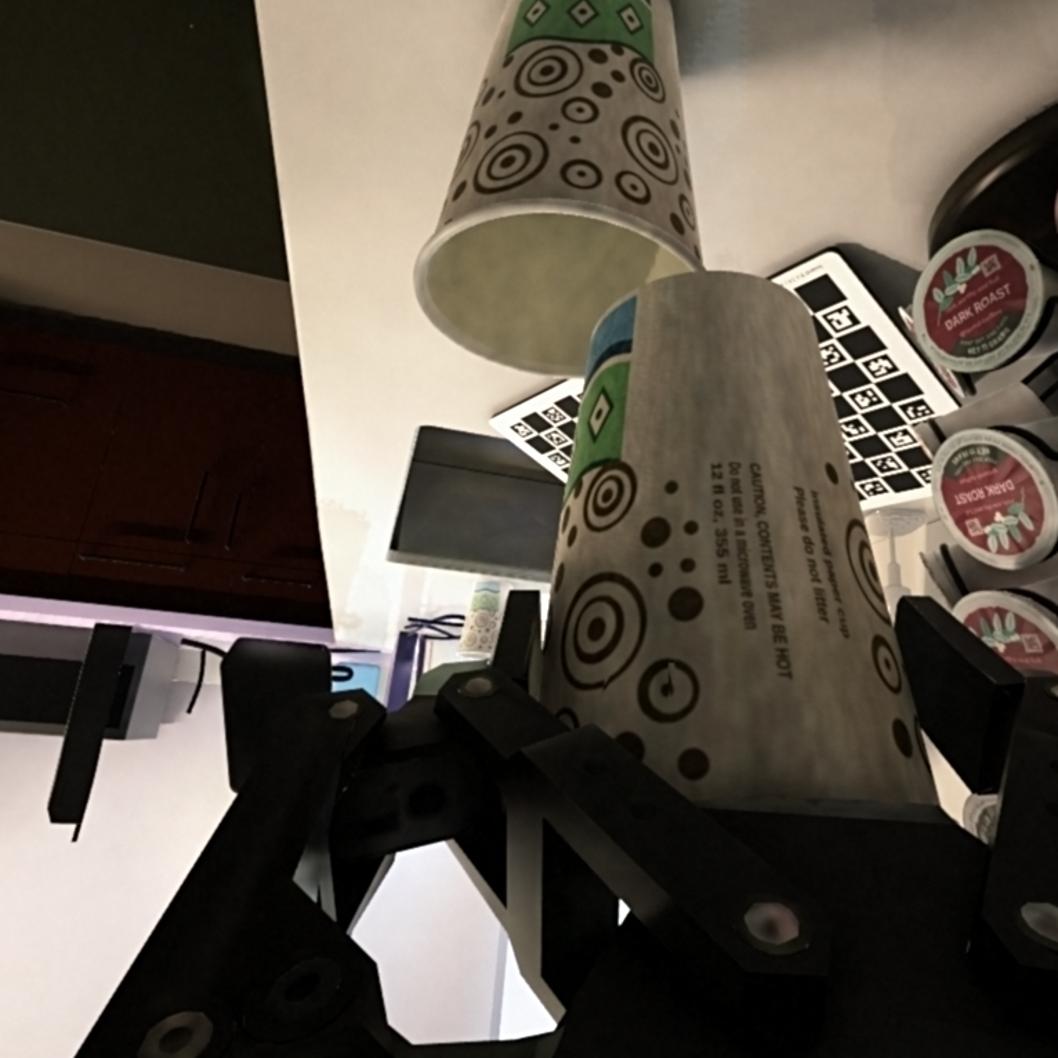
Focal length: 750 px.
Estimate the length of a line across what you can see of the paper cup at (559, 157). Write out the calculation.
Real span ≈ 6.9 cm
Edge pixels: (468, 125), (696, 205)
Apparent span = sqrt((696 - 468)^2 + (205 - 125)^2) = 242 px
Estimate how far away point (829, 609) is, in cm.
13.0
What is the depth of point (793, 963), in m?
0.064
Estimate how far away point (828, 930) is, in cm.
6.7
